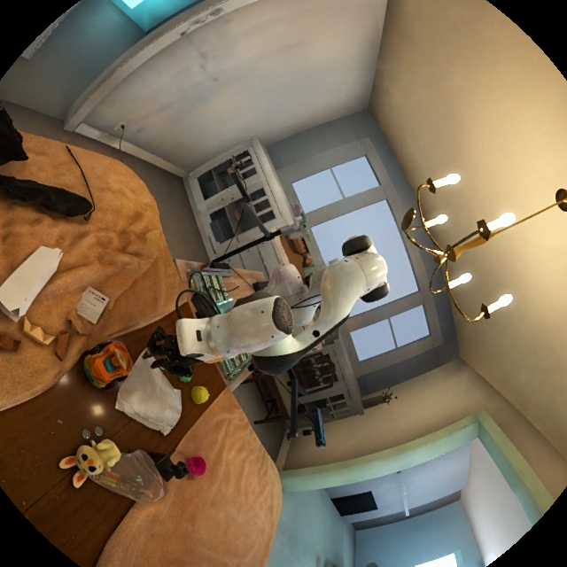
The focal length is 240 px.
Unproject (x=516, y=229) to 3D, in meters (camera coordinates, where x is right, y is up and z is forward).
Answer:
(1.510, 0.354, 1.008)

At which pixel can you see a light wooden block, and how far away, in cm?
(27, 328), 24.5 cm

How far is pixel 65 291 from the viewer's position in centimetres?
36.9

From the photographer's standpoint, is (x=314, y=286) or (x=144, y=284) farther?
(x=314, y=286)

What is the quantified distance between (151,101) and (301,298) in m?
1.849

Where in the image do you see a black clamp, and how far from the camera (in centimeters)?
[166,473], 36.1 centimeters

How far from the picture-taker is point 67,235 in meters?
0.401

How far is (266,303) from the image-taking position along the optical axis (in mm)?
397

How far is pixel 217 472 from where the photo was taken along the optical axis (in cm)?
56.3

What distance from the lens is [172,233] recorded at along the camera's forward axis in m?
2.118

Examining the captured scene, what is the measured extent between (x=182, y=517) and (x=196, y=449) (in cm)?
21.9

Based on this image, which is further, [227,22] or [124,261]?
[227,22]

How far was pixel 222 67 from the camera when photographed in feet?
4.088

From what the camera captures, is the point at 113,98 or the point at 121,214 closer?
the point at 121,214

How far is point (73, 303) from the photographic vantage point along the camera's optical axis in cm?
38.3

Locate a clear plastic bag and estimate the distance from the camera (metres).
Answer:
(132,479), 0.303 metres

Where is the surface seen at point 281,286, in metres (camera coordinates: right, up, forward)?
(-0.008, -0.012, 0.901)

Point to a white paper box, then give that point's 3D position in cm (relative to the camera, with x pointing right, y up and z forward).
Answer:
(11, 296), at (-43.4, -2.1, 20.4)

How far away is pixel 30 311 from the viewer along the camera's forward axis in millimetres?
273

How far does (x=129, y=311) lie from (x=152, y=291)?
0.411 ft

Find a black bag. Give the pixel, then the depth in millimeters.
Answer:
(51, 194), 319 millimeters

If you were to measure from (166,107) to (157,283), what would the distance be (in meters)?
1.697

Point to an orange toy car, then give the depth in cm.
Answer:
(107,370), 37.6 cm
